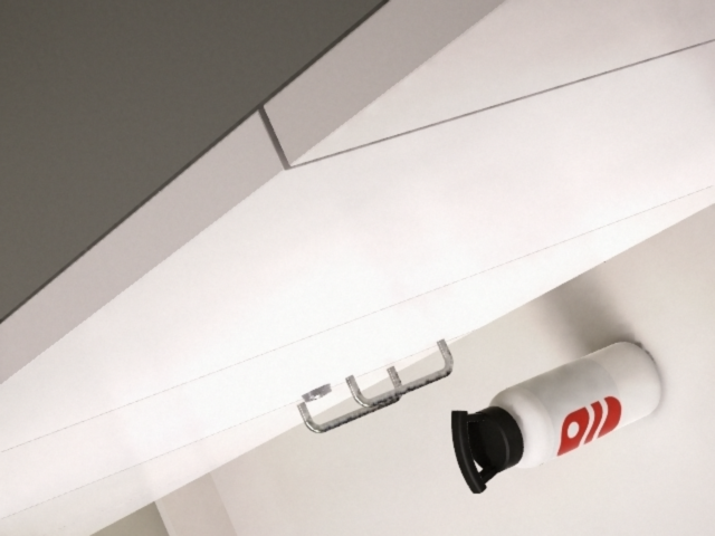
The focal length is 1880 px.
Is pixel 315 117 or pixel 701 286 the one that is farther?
pixel 701 286

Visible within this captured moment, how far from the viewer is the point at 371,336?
1221 mm

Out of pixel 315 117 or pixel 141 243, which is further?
pixel 141 243

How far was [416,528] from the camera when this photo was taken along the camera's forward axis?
101.81 inches

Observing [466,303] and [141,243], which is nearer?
[141,243]

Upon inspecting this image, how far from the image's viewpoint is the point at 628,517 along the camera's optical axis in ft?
7.39

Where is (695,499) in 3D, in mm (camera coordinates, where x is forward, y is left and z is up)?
(2160, -389, -267)

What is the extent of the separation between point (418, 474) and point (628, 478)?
1.297ft

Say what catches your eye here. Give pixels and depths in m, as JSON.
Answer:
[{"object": "white water bottle", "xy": [625, 395], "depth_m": 2.110}]

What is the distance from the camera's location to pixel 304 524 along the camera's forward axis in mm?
2795

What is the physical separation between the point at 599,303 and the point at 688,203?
0.90m

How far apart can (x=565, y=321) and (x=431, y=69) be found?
5.875 ft

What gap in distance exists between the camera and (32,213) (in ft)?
2.08

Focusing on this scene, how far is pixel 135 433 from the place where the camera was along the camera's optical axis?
115.4 cm

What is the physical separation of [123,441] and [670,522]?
1166 millimetres

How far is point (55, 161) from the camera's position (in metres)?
0.61

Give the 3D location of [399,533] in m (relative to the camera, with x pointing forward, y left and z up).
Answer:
(2.619, -0.058, -0.370)

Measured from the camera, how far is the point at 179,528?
9.516ft
